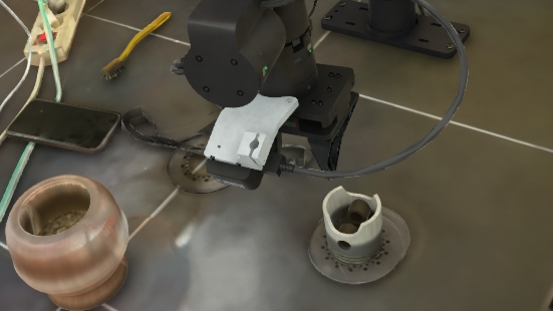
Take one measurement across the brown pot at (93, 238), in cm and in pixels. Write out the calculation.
Actual size ~ 11.3 cm
Opposite edges: (7, 242), (127, 242)
Size in pixels = 127 - 7 = 120 px
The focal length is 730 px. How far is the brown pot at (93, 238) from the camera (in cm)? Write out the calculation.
Distance = focal length * actual size / size in pixels = 730 * 11.3 / 120 = 68.7 cm
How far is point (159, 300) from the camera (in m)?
0.741
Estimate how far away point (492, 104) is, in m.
0.877
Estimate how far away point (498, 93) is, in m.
0.890
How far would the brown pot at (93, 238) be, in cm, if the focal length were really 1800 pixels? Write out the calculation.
Distance = focal length * actual size / size in pixels = 1800 * 11.3 / 120 = 169.5 cm
